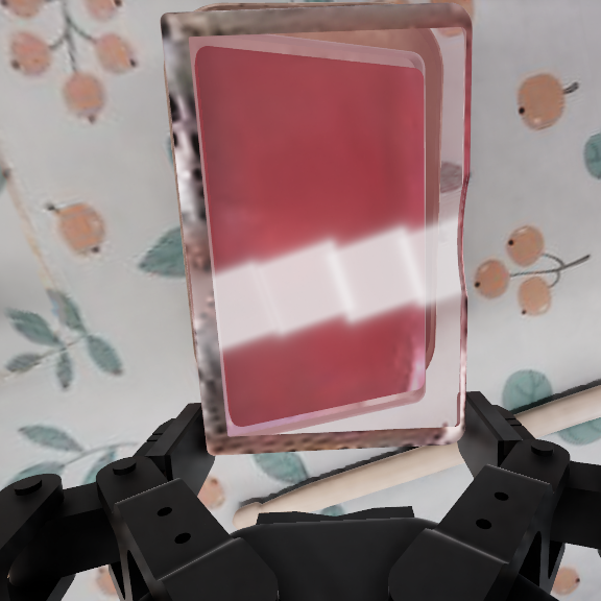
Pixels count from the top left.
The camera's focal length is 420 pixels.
would the red flat case @ column 288, row 320 be more than 17 centimeters across
Answer yes or no.
No.
Please tell me how long the red flat case @ column 288, row 320 is. Round it.
Roughly 13 centimeters.
